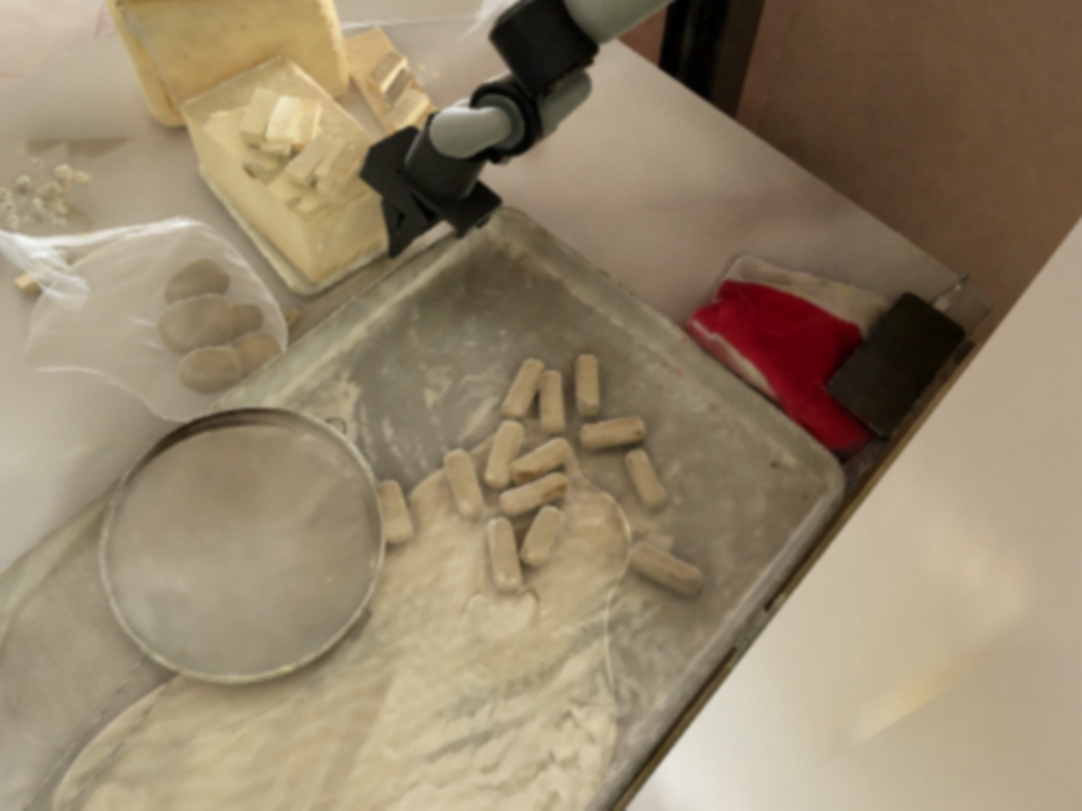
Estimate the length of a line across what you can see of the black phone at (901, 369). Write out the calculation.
Physical size ≈ 7.0 cm
Edge pixels: (863, 341), (925, 387)
Size in pixels = sqrt((925 - 863)^2 + (387 - 341)^2) = 77 px
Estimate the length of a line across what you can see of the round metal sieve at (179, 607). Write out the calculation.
Physical size ≈ 15.9 cm
Edge pixels: (117, 488), (218, 680)
Size in pixels = sqrt((218 - 117)^2 + (680 - 488)^2) = 217 px
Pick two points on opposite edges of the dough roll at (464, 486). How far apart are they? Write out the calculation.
Physical size ≈ 5.6 cm
Edge pixels: (453, 452), (474, 516)
Size in pixels = sqrt((474 - 453)^2 + (516 - 452)^2) = 67 px
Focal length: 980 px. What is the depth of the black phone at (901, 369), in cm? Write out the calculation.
Depth = focal length * physical size / size in pixels = 980 * 7.0 / 77 = 89.1 cm
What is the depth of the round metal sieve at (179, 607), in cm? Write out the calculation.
Depth = focal length * physical size / size in pixels = 980 * 15.9 / 217 = 71.8 cm
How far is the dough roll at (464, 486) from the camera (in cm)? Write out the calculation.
Depth = focal length * physical size / size in pixels = 980 * 5.6 / 67 = 81.9 cm
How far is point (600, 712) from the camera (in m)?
0.716
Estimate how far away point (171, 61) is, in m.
0.874
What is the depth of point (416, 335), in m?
0.861
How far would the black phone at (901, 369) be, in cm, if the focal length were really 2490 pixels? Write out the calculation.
Depth = focal length * physical size / size in pixels = 2490 * 7.0 / 77 = 226.4 cm
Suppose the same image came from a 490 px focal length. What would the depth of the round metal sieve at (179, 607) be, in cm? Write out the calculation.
Depth = focal length * physical size / size in pixels = 490 * 15.9 / 217 = 35.9 cm
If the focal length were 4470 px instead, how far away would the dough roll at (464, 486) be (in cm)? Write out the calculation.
Depth = focal length * physical size / size in pixels = 4470 * 5.6 / 67 = 373.6 cm
